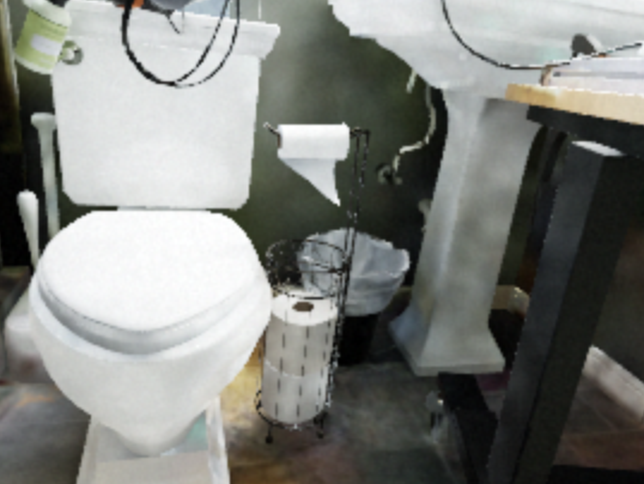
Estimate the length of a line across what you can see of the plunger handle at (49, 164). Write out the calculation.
True span ≈ 25.3 cm
Edges: (42, 112), (59, 224)
Span in the image = √((59 - 42)² + (224 - 112)²) = 113 px
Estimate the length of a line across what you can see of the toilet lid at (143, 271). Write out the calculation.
True span ≈ 29.3 cm
Edges: (41, 271), (251, 271)
Span in the image = 251 - 41 = 210 px
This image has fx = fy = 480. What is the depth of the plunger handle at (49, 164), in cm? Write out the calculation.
Depth = focal length · true span / span in the image = 480 · 25.3 / 113 = 107.5 cm
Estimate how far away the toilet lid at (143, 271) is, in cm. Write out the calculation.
Depth = focal length · true span / span in the image = 480 · 29.3 / 210 = 67.0 cm
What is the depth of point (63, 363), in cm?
60.1
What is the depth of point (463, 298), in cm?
124.8
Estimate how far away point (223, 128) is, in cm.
103.8
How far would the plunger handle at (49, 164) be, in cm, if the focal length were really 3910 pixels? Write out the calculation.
Depth = focal length · true span / span in the image = 3910 · 25.3 / 113 = 875.4 cm
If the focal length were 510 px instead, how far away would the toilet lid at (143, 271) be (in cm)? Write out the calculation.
Depth = focal length · true span / span in the image = 510 · 29.3 / 210 = 71.2 cm
